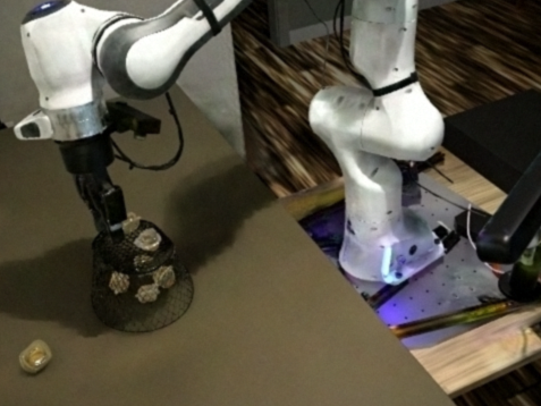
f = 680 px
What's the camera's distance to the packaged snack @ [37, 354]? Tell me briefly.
Maybe 1069mm.
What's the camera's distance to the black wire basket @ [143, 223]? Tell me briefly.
Maybe 1194mm.
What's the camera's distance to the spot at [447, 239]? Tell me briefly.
Maybe 1484mm.
